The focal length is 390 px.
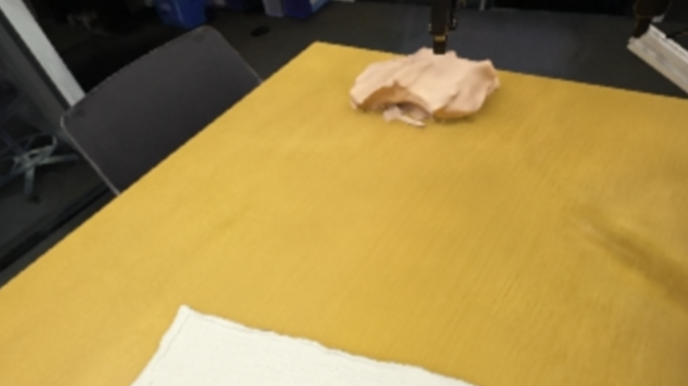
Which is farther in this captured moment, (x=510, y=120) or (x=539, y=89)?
(x=539, y=89)

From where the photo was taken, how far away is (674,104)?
2.545ft

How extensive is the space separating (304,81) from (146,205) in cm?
49.7

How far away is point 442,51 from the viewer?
0.72 m

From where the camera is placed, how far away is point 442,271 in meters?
0.57

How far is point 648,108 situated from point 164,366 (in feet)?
3.00

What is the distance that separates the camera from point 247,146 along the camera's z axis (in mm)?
828

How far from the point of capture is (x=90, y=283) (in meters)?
0.60

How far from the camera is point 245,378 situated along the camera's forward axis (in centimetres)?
47.4

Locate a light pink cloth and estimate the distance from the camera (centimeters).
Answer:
(434, 89), 77.0 centimeters

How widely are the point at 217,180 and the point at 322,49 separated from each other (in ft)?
1.79

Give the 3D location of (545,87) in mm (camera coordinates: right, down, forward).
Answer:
(392, -208, 854)

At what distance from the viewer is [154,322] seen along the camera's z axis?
54.5 cm

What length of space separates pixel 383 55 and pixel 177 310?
796 millimetres

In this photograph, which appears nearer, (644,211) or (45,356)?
(45,356)

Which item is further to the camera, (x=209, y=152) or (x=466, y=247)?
(x=209, y=152)

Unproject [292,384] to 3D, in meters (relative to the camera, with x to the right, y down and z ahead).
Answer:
(-0.070, 0.241, 0.466)

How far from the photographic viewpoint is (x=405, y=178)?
27.95 inches
